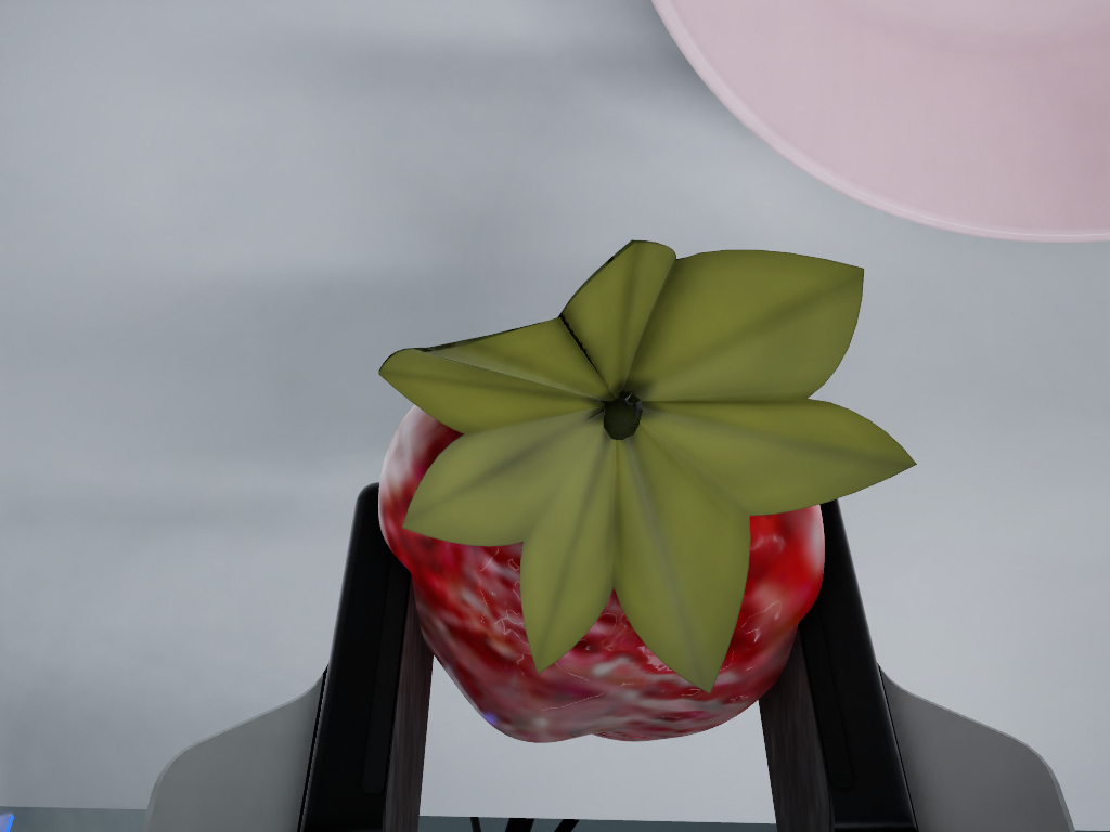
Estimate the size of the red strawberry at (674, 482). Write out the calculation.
Physical size ≈ 4.2 cm
Opposite edges: (398, 558), (880, 427)
Apparent size = √((880 − 398)² + (558 − 427)²) = 499 px
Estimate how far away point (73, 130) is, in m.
0.190
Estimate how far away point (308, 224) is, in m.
0.201
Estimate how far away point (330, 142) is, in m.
0.190
